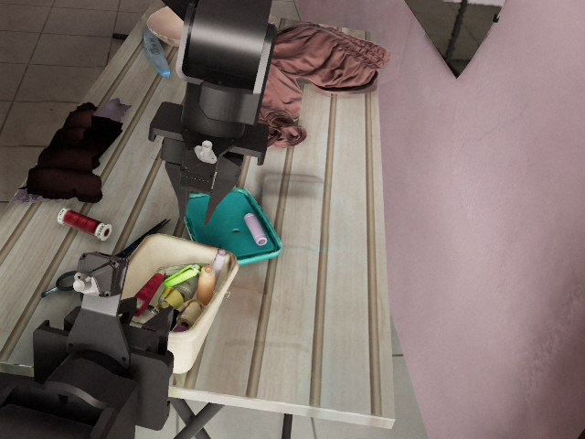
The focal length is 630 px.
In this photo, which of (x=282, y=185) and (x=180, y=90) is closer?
(x=282, y=185)

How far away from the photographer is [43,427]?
376mm

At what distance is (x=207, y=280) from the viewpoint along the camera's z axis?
0.624 metres

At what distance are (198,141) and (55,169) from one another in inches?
12.18

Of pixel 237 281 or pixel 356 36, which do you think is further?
pixel 356 36

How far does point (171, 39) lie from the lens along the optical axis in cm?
106.0

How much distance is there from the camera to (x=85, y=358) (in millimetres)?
438

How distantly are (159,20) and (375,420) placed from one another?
2.692ft

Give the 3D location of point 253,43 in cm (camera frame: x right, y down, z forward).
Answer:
(-3.1, -14.0, 50.4)

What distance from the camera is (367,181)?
34.02 inches

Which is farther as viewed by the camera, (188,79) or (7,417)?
(188,79)

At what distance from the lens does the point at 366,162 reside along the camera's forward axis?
0.901 m

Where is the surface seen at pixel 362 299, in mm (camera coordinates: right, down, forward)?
(76, 87, 688)

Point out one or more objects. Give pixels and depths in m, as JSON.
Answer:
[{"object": "lilac thread spool", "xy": [252, 223], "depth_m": 0.727}, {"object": "red thread spool", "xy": [94, 227], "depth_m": 0.700}]

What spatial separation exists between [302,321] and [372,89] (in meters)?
0.530

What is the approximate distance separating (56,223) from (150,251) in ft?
0.480

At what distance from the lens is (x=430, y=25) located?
1478mm

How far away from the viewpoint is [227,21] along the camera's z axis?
50.1cm
